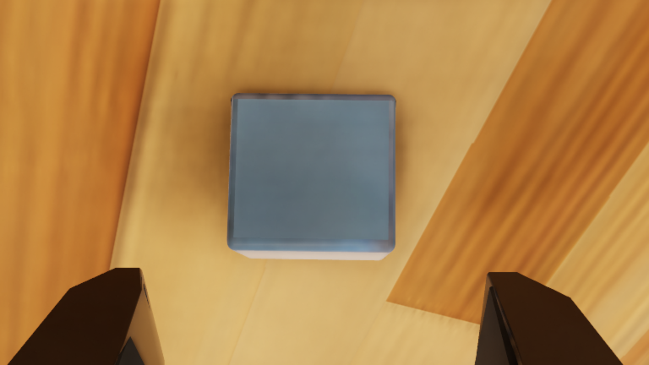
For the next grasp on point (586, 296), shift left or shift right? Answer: Right, I think.
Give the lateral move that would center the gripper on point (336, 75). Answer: Probably 3mm to the right.
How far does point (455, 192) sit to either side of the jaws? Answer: Should be 27mm to the right.
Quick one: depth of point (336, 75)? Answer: It's 121mm away.
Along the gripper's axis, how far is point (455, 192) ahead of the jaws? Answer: 32mm along the approach axis.
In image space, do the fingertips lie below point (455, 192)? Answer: Yes.
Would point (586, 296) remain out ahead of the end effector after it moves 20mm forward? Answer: Yes.
